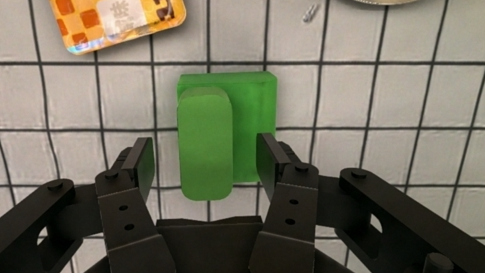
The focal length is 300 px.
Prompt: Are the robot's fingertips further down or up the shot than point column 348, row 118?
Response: In the shot, the robot's fingertips appear further down.

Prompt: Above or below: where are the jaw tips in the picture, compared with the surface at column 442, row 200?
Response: In the picture, the jaw tips are above the surface at column 442, row 200.

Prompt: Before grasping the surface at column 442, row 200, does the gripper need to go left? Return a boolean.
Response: false

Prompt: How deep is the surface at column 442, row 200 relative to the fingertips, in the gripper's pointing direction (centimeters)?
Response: 6.2 cm along the approach axis.

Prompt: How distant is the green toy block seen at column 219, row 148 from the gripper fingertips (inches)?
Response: roughly 0.4 in

